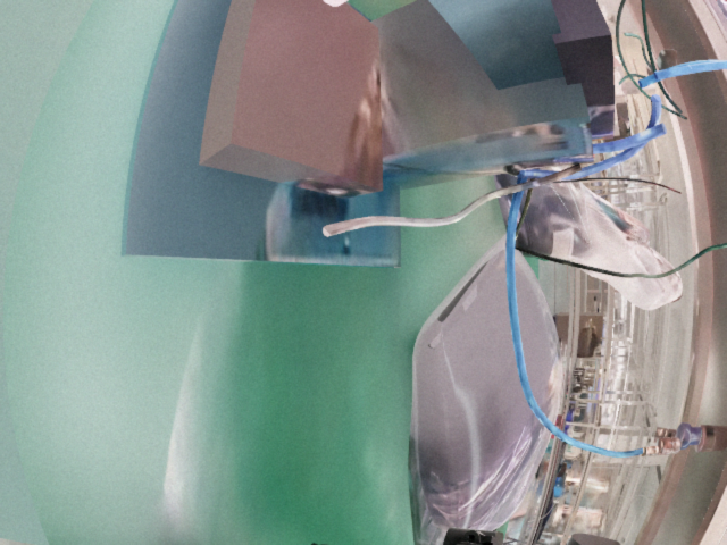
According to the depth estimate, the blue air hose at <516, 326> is 10.7 inches from the camera.
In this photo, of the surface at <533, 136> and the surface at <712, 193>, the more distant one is the surface at <712, 193>.
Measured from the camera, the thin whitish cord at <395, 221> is 8.8 inches away.
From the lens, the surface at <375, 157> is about 8.8 inches away.
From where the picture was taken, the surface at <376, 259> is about 11.1 inches away.
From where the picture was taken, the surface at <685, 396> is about 14.6 inches away.
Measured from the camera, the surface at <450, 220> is 9.6 inches away.
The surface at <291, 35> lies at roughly 6.4 inches from the camera.
